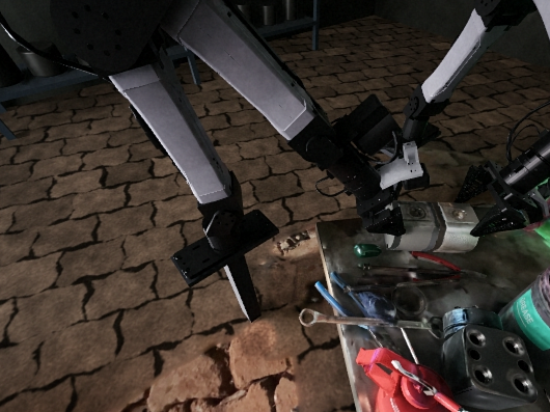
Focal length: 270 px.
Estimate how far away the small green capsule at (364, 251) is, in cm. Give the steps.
Real span ≈ 5.6 cm
Endpoints: (354, 251), (381, 251)
Apparent span = 381 − 354 = 27 px
Distance from the camera = focal length × real span ÷ apparent span = 270 × 5.6 ÷ 27 = 56.0 cm
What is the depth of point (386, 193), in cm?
45.9
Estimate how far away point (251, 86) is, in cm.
31.5
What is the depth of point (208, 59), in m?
0.285
